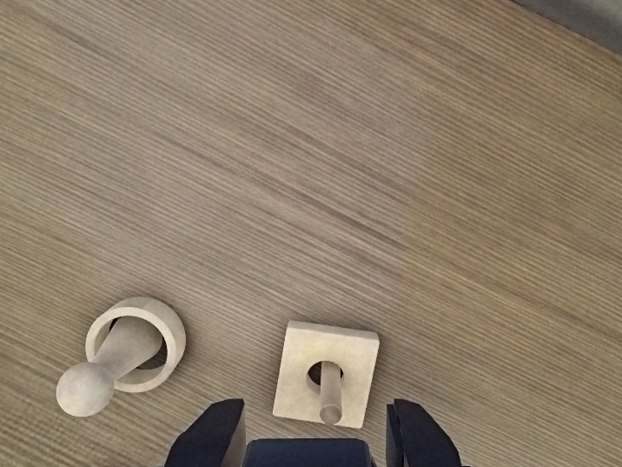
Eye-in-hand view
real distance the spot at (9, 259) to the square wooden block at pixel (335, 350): 15.9cm.
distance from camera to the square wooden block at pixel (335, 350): 23.2cm.
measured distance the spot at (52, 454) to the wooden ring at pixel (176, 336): 9.8cm.
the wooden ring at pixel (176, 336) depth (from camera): 23.2cm.
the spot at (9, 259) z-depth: 24.2cm.
